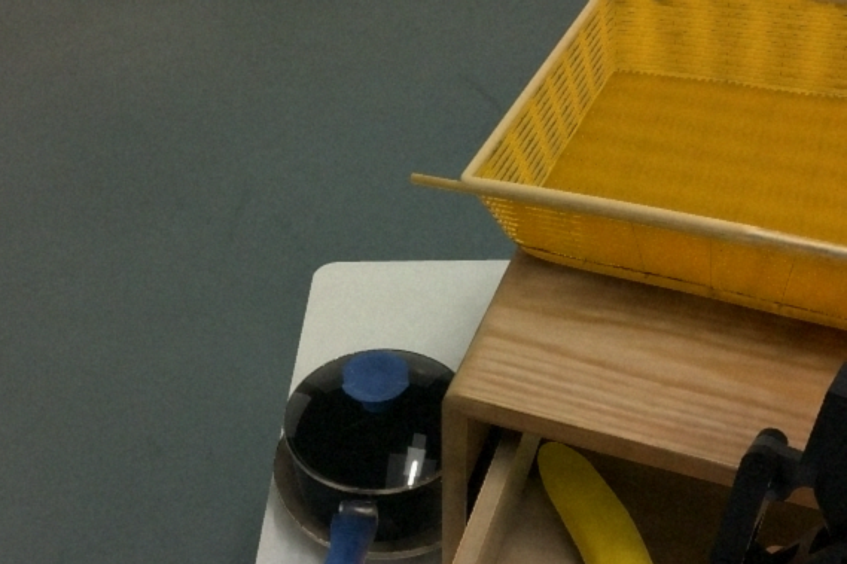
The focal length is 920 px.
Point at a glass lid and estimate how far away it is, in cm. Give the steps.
Location: (377, 417)
Edge pixels: (356, 492), (375, 349)
Apparent size = sqrt((375 - 356)^2 + (492 - 349)^2) = 144 px
Physical size ≈ 12.8 cm
Distance = focal length * physical size / apparent size = 920 * 12.8 / 144 = 81.8 cm
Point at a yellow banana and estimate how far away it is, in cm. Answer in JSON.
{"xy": [584, 500], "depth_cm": 54.3}
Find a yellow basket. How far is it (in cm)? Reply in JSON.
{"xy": [745, 220], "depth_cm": 58.0}
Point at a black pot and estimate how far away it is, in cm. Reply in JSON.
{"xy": [358, 518], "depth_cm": 74.9}
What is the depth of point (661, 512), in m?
0.57
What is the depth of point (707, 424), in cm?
47.3
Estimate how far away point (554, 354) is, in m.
0.52
